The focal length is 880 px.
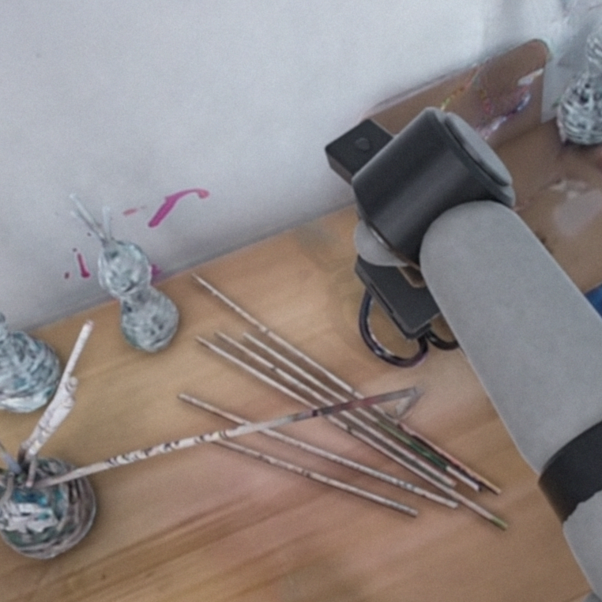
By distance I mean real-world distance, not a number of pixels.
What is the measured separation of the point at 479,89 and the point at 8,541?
514 mm

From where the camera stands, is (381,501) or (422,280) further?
(381,501)

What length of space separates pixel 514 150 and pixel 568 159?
0.158ft

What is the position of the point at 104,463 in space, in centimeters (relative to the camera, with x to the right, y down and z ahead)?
(-13.0, 10.8, 58.5)

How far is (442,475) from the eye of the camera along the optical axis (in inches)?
25.01

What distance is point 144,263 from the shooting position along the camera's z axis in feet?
2.210

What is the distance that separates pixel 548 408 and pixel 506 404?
0.073 feet

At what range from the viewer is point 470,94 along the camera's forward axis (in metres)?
0.740

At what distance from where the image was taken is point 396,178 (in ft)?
1.346

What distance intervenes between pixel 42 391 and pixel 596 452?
47.4 centimetres

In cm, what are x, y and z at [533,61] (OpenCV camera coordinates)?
(20.0, -20.6, 74.8)

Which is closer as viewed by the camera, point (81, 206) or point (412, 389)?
point (412, 389)

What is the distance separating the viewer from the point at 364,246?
1.442ft

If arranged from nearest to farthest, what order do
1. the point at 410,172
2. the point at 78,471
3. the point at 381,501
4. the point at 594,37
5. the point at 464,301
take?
1. the point at 464,301
2. the point at 410,172
3. the point at 78,471
4. the point at 381,501
5. the point at 594,37

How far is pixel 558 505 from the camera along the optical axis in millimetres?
340

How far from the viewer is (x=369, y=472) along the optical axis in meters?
0.643

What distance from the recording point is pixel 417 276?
0.475 metres
